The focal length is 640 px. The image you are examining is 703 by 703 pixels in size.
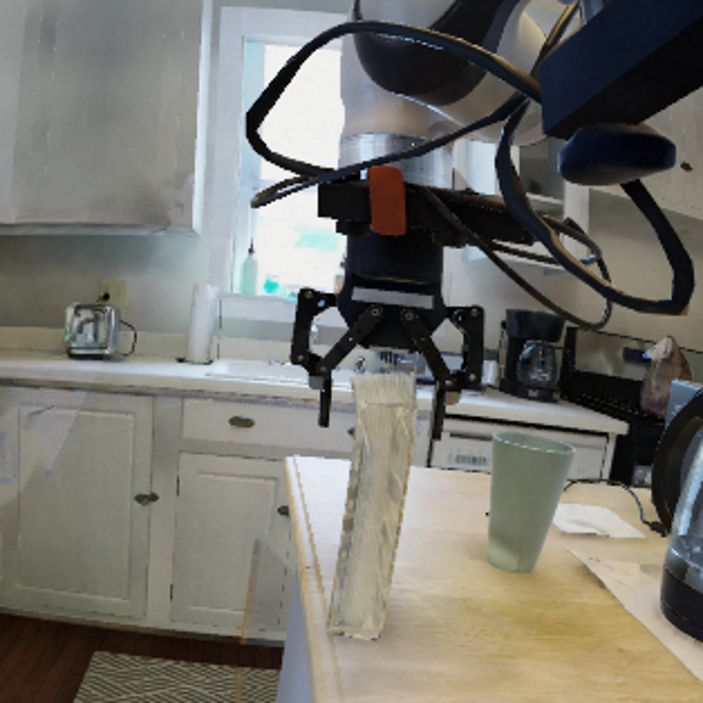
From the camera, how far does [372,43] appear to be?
348 mm

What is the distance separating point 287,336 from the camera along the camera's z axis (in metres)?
2.421

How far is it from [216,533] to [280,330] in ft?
2.837

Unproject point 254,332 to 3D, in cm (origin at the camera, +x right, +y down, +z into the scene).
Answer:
(-36.3, -7.2, 240.2)

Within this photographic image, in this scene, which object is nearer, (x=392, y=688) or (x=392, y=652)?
(x=392, y=688)

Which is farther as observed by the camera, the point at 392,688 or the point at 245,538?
the point at 245,538

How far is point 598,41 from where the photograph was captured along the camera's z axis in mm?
154

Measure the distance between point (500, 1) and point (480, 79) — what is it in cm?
5.0

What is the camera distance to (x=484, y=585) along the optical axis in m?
0.569

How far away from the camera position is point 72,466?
1754mm

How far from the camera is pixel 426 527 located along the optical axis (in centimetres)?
72.3

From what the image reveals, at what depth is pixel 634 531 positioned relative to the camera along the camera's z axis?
0.799 meters

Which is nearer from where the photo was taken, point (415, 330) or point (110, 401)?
point (415, 330)

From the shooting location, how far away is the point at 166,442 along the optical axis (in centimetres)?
178.4

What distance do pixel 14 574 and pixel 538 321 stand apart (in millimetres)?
1956

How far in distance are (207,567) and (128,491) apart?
0.337 metres

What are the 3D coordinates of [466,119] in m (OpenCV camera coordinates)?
(0.082, -0.151, 0.408)
